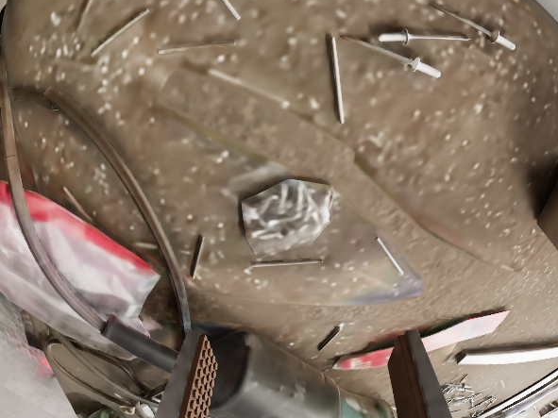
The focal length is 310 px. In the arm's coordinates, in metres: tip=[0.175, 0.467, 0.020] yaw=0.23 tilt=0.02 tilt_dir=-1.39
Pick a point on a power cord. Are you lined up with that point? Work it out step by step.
Power cord: at (147, 212)
Going straight down, the gripper lands at: (302, 249)
Gap right in the picture ~ -0.075 m
Gap up in the picture ~ 0.027 m
Picture right, in the arm's axes = (cos(yaw), sin(yaw)) = (cos(0.23), sin(0.23)) = (0.974, 0.228)
Picture up, in the arm's axes = (-sin(yaw), cos(yaw)) = (-0.228, 0.974)
Move = gap right * picture right + gap up * picture up = -0.075 * (0.974, 0.228) + 0.027 * (-0.228, 0.974) = (-0.079, 0.009) m
Goal = tip + move = (0.175, 0.467) + (-0.079, 0.009) = (0.096, 0.476) m
Length of the move = sqrt((-0.079)**2 + 0.009**2) = 0.080 m
Lined up (within 0.02 m)? 0.080 >= 0.02, so no
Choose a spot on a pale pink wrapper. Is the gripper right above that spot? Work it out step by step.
Pale pink wrapper: at (477, 328)
Going straight down, the gripper lands at: (302, 249)
Gap right in the picture ~ 0.129 m
Gap up in the picture ~ -0.079 m
Picture right, in the arm's axes = (cos(yaw), sin(yaw)) = (cos(0.23), sin(0.23)) = (0.974, 0.228)
Picture up, in the arm's axes = (-sin(yaw), cos(yaw)) = (-0.228, 0.974)
Move = gap right * picture right + gap up * picture up = 0.129 * (0.974, 0.228) + (-0.079) * (-0.228, 0.974) = (0.144, -0.048) m
Goal = tip + move = (0.175, 0.467) + (0.144, -0.048) = (0.319, 0.419) m
Length of the move = sqrt(0.144**2 + (-0.048)**2) = 0.152 m
Lined up (within 0.02 m)? 0.152 >= 0.02, so no
